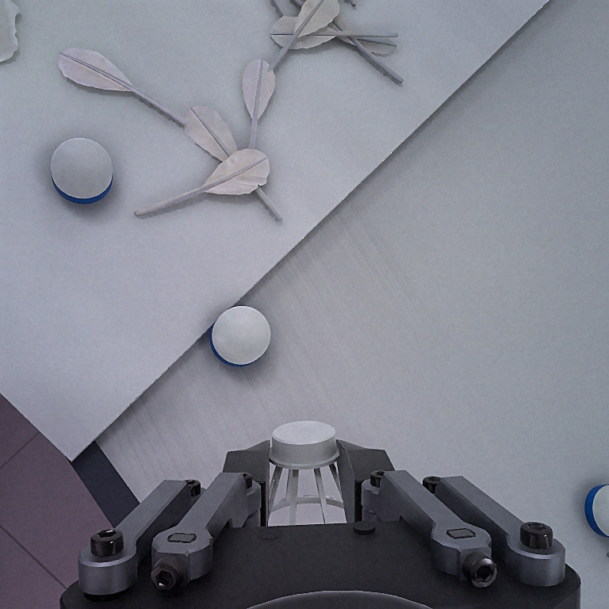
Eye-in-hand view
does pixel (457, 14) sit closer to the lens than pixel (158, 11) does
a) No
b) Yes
a)

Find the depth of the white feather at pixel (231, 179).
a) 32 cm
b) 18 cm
a)

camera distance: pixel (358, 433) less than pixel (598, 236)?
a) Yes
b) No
a)

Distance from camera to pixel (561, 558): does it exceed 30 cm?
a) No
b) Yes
a)

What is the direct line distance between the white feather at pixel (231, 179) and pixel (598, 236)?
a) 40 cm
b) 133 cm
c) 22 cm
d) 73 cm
c)

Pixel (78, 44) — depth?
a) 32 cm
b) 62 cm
a)

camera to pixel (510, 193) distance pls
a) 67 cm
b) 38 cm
b)

